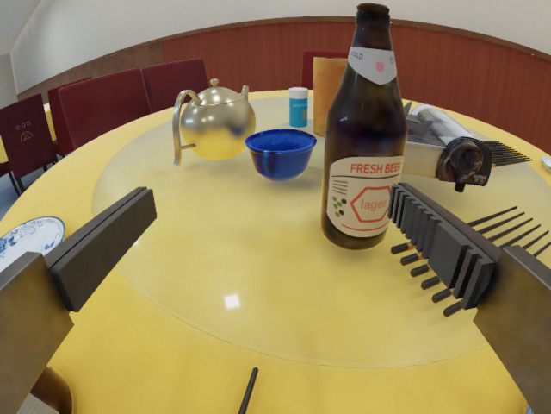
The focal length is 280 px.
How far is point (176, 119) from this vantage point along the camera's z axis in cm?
37.1

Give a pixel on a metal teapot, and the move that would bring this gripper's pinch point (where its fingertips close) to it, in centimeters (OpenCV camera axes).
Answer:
[218,138], offset (-8.6, -10.3, 31.6)

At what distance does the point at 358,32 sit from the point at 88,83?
1.160m

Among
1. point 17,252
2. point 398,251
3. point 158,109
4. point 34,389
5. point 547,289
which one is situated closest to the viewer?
point 547,289

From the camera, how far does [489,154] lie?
0.964ft

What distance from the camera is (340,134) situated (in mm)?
211

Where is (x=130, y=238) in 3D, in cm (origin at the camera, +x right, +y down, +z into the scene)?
(-4.4, 1.0, 7.7)

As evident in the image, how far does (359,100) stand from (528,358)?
0.198 meters

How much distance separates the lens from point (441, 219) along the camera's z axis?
0.064 meters

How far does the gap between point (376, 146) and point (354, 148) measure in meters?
0.018

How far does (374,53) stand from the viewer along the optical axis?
0.179 m

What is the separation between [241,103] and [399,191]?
1.260 feet

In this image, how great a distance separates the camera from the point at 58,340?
1.68 inches

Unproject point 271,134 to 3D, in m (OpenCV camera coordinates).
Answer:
(-0.006, -0.112, 0.426)

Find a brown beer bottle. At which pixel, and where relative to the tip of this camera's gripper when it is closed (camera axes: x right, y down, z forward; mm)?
(352, 127), offset (60, -59, 105)

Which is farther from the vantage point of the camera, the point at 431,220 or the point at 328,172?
the point at 328,172

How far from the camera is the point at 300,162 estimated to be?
0.369m

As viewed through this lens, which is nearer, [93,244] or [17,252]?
[93,244]

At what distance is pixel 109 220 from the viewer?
0.221 feet

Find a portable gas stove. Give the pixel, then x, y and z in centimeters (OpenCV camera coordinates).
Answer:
(441, 158), at (22.1, -6.5, 32.3)

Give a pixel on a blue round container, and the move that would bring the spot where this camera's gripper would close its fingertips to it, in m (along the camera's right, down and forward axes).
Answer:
[288, 164], offset (0.019, -0.054, 0.265)
